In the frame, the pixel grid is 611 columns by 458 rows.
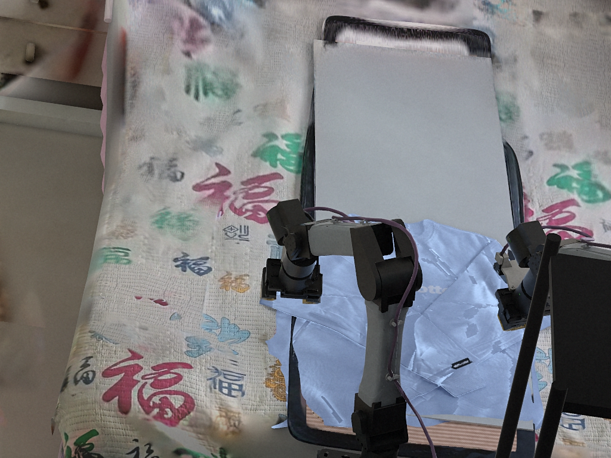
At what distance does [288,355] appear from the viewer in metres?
4.522

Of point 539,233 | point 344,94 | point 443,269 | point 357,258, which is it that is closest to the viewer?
point 357,258

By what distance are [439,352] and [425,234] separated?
0.400 meters

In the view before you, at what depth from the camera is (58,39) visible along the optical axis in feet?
18.999

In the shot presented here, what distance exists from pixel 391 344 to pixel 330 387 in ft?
1.178

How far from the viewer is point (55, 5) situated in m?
5.741

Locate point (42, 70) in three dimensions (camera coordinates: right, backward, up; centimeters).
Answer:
(-62.7, -584.0, 37.9)

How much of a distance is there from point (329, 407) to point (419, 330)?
0.301 meters

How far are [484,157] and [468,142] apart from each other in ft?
0.202

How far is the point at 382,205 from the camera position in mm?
4970

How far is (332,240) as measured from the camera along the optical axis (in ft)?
13.696

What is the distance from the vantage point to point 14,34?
5791mm

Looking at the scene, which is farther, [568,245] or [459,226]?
[459,226]

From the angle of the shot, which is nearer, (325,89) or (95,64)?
(325,89)

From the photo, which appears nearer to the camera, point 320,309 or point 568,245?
point 568,245

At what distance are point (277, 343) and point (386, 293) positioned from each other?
1.832ft

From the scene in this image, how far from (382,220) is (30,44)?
1.929 meters

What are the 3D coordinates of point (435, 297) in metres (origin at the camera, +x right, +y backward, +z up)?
(0.250, -4.709, -0.132)

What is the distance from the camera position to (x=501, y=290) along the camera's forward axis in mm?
4436

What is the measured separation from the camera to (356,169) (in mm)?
5074

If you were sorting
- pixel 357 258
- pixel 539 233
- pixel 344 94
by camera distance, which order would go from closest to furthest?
pixel 357 258 < pixel 539 233 < pixel 344 94

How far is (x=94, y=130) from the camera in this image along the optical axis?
19.203 ft

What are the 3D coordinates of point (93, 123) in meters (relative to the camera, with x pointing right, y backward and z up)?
(-0.505, -5.842, 0.252)
